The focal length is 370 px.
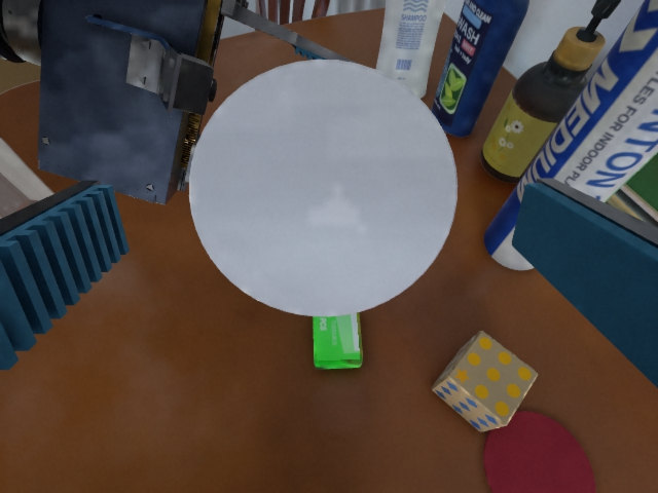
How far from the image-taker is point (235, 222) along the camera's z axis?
98mm

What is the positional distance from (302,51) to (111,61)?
103 mm

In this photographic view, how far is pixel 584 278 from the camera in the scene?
65 mm

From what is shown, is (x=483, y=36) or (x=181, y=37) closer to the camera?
(x=181, y=37)

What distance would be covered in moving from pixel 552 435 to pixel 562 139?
0.254 m

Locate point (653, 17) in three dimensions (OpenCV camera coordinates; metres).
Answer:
(0.186, -0.131, 0.215)

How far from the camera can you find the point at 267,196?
96 mm

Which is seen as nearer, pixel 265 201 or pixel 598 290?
pixel 598 290

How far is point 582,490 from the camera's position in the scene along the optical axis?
12.18 inches

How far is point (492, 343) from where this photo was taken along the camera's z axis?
0.319 metres

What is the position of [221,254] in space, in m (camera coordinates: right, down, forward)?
(-0.029, 0.002, 0.102)

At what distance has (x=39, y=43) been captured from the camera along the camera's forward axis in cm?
19.2

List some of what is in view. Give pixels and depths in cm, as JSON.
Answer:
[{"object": "patterned beige block", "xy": [476, 383], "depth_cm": 30.2}, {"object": "blue pump bottle", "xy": [454, 103], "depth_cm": 48.6}]

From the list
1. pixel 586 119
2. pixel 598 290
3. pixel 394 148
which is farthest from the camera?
pixel 586 119

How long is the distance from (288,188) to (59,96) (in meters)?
0.189

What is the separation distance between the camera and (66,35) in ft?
0.632

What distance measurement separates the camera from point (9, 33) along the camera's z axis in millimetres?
189
